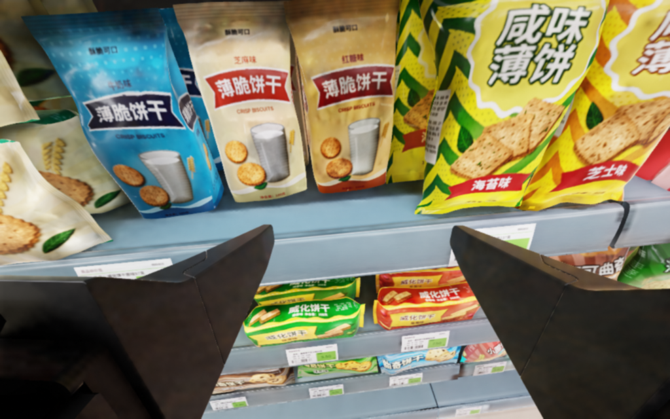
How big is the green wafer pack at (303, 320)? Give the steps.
True size ~ 18.2 cm
Edges: (244, 327), (363, 314)
Size in pixels = sqrt((363 - 244)**2 + (327 - 314)**2) = 120 px
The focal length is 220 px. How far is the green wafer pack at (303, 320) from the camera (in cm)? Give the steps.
Distance = focal length * true size / size in pixels = 220 * 18.2 / 120 = 33.4 cm
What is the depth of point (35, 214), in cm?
17.1
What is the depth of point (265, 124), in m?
0.21
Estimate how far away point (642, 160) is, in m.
0.18
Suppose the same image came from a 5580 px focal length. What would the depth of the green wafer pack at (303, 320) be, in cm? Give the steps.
Distance = focal length * true size / size in pixels = 5580 * 18.2 / 120 = 846.3 cm
